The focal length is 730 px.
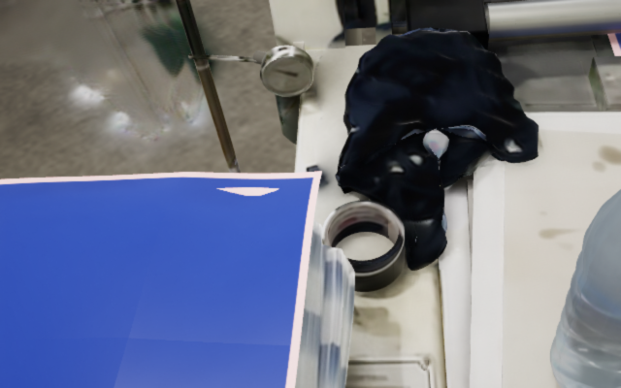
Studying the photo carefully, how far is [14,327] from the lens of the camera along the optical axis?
20.80 inches

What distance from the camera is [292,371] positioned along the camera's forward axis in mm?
479

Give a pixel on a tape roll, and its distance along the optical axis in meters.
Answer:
(360, 216), 0.799 meters

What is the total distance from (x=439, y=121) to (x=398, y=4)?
10.21 inches

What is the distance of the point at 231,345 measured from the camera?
49.6 centimetres

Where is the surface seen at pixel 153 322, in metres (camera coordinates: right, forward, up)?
(-0.110, 0.512, -0.090)

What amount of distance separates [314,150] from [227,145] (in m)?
0.309

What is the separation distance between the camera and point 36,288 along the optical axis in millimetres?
548

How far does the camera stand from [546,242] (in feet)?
2.462

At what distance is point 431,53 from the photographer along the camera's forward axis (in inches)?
35.18

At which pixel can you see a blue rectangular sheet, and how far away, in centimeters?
(248, 190), 60.1 centimeters

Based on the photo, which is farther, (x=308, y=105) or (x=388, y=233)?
(x=308, y=105)

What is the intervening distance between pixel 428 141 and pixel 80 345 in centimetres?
44.9

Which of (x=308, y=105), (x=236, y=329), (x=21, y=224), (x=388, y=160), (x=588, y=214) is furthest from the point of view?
(x=308, y=105)

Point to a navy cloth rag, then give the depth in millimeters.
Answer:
[414, 109], 856 millimeters

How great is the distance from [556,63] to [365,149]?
332mm

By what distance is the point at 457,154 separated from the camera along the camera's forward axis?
80.9cm

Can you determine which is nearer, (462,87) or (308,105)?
(462,87)

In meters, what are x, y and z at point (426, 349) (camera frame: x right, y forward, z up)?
(0.114, 0.718, -0.153)

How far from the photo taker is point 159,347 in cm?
49.8

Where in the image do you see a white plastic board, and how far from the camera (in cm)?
(486, 350), 68.2 cm
